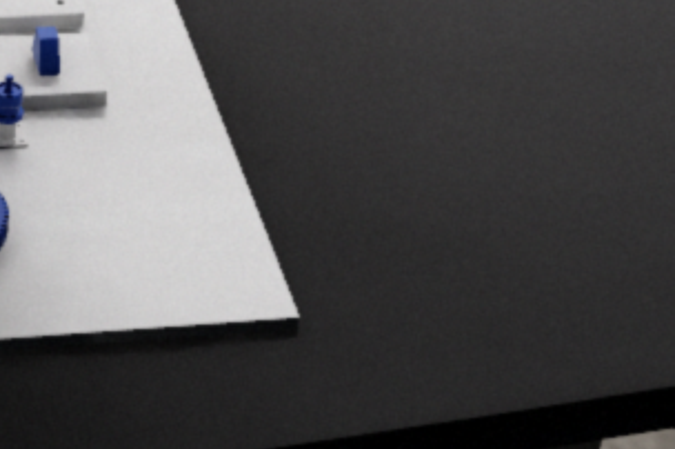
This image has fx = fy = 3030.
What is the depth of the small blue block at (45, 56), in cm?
138.9
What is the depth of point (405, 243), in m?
1.326
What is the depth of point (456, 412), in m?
1.235
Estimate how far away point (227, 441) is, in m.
1.210
